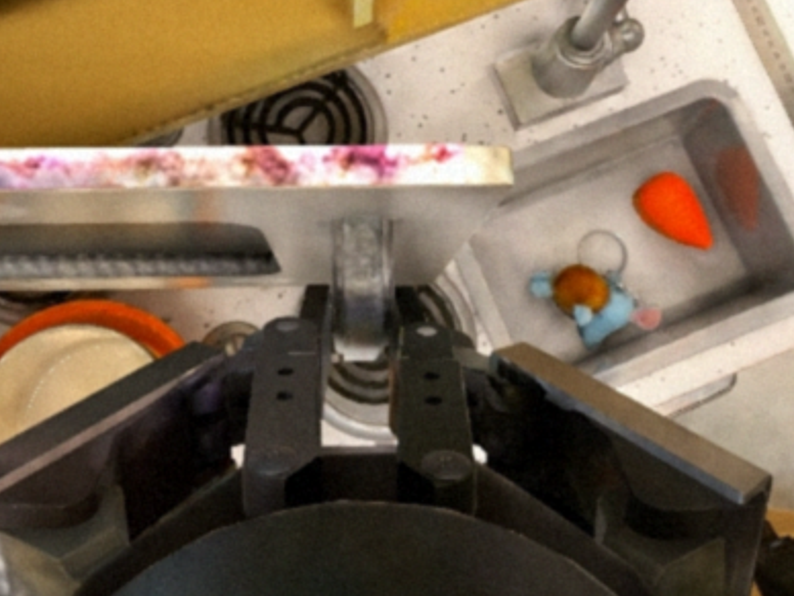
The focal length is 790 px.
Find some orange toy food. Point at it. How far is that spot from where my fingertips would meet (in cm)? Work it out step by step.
Where the fingertips would meet: at (359, 323), depth ≈ 21.6 cm
Orange toy food: at (662, 191), depth ≈ 63.6 cm
Ahead = object depth − fingertip depth = 63.6 − 21.6 = 42.0 cm
Right of the fingertips ≈ 24.7 cm
Down from the fingertips ≈ -6.1 cm
Total distance = √(ahead² + right² + down²) = √(42.0² + 24.7² + (-6.1)²) = 49.1 cm
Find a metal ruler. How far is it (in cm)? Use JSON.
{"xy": [788, 84], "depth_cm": 60.5}
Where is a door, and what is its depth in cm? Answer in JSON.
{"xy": [402, 216], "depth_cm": 19.6}
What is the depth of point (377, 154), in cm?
16.8
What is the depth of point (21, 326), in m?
0.502
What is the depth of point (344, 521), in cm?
7.8
